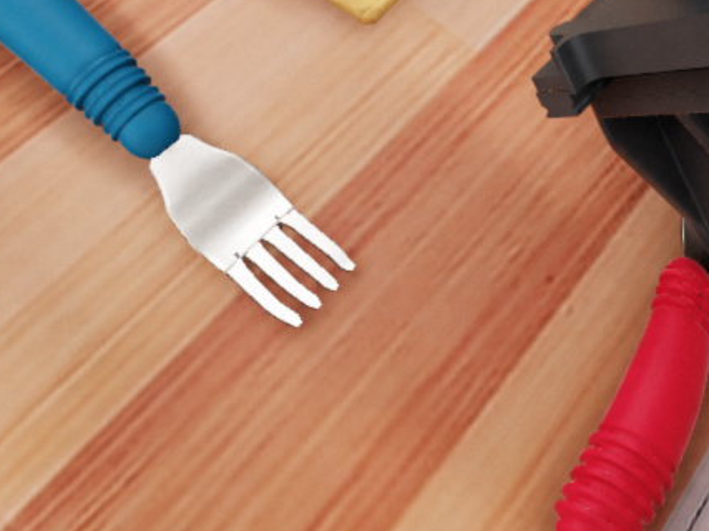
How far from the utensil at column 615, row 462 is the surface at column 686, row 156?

7.8 centimeters

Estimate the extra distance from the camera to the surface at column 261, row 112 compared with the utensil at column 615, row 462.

3.7 centimeters

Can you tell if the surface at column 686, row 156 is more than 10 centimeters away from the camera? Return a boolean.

True

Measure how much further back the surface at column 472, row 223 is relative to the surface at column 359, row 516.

3.1 centimeters

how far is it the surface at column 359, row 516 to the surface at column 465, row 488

2.7 centimeters

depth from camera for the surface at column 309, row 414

20.0 centimeters

